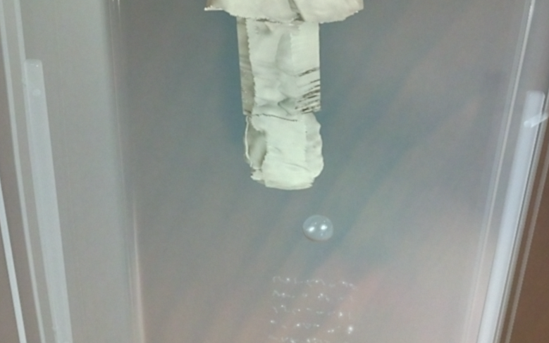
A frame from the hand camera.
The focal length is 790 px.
Who is nearer to the camera, the spot at column 251, row 52 or the clear plastic container seen at column 500, row 277? Answer: The spot at column 251, row 52 is the nearer one.
what is distance of the spot at column 247, row 139 to the camera Answer: I'd say 202 mm.
Could you check if the spot at column 311, row 43 is closer to the camera than 80 mm? Write 1 for yes and 0 for no. Answer: 0
Tell me if the spot at column 298, row 120 is nearer to the camera than 90 mm. Write 1 for yes and 0 for no. Answer: 0
Guess how far the spot at column 256, row 109 is from the lens. Answer: Somewhere near 193 mm.
How far does the clear plastic container seen at column 500, row 277 sit from the spot at column 256, row 175? Answer: It comes to 75 mm.
Quick sanity check: the spot at column 304, row 112 more than 300 mm out from the camera? Write 1 for yes and 0 for no. Answer: 0
Is the spot at column 256, row 175 more distant from the camera than 400 mm? Write 1 for yes and 0 for no. Answer: 0
